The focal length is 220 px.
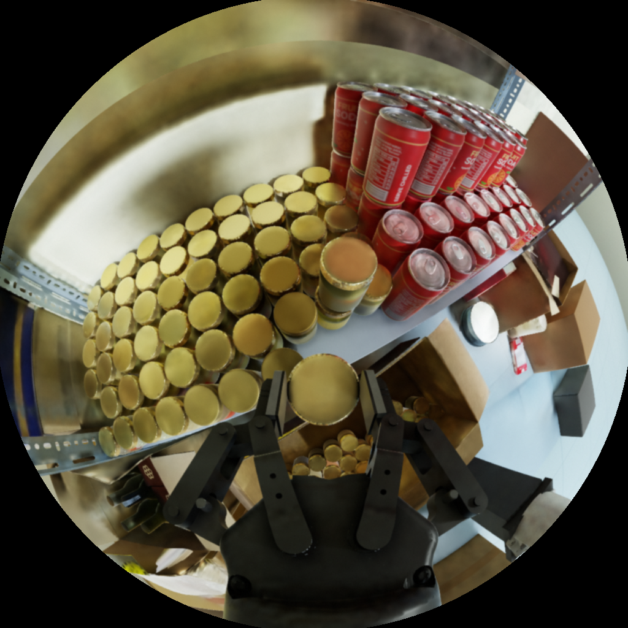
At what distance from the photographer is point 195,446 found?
43.8cm

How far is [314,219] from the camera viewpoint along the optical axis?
286mm

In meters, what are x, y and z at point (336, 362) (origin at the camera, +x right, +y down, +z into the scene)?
(0.015, 0.032, 0.144)

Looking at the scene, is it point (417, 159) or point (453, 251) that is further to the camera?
point (453, 251)

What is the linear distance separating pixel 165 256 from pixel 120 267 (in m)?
0.110

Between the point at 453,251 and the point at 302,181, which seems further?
the point at 302,181

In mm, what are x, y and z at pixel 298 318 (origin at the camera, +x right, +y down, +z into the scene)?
(-17, 5, 244)

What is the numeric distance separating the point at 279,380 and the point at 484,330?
81.0 cm

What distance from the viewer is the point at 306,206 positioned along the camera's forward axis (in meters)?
0.294

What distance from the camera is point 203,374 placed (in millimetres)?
246

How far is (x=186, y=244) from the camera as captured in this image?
0.300 metres

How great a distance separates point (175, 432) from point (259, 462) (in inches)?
8.31

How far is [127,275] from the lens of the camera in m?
0.266

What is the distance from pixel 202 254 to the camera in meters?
0.270

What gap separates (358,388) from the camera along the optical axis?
13.9cm

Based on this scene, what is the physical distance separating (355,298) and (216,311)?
162mm

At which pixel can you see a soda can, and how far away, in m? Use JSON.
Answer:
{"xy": [403, 302], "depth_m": 0.254}

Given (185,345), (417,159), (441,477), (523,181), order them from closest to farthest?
(441,477) < (417,159) < (185,345) < (523,181)
